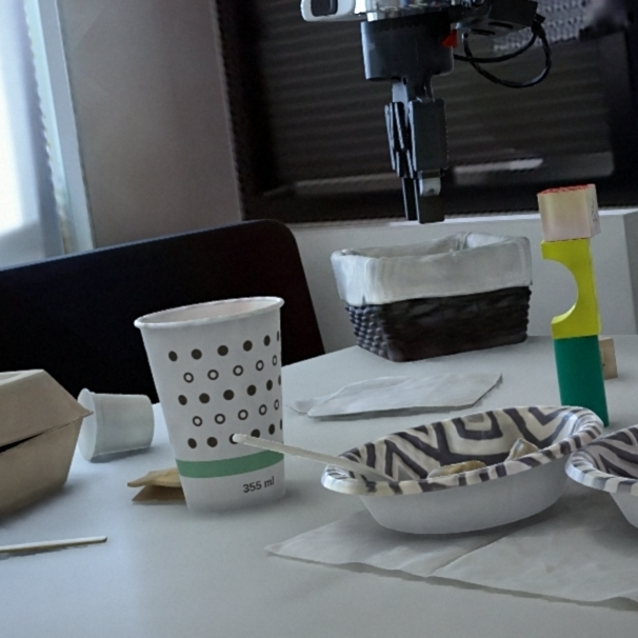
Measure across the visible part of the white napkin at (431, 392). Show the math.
Physical span ≈ 12.5 cm
Opposite edges: (328, 398), (491, 389)
Span in pixels = √((491 − 328)² + (398 − 389)²) = 163 px
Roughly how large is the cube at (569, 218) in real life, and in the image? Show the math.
Physical span ≈ 3.4 cm
Opposite edges: (566, 187), (572, 239)
Span in pixels = √((572 − 566)² + (239 − 187)²) = 52 px
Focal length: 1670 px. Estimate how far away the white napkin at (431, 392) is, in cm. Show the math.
Depth = focal length × physical span ÷ span in pixels = 1670 × 12.5 ÷ 163 = 128.1 cm
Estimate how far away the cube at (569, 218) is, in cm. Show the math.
Depth = focal length × physical span ÷ span in pixels = 1670 × 3.4 ÷ 52 = 109.2 cm
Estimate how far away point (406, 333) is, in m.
1.41
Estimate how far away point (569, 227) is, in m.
1.03
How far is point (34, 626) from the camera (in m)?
0.78
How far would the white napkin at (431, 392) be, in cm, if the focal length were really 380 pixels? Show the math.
Depth = focal length × physical span ÷ span in pixels = 380 × 12.5 ÷ 163 = 29.1 cm
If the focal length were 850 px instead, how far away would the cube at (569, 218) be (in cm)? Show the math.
Depth = focal length × physical span ÷ span in pixels = 850 × 3.4 ÷ 52 = 55.6 cm
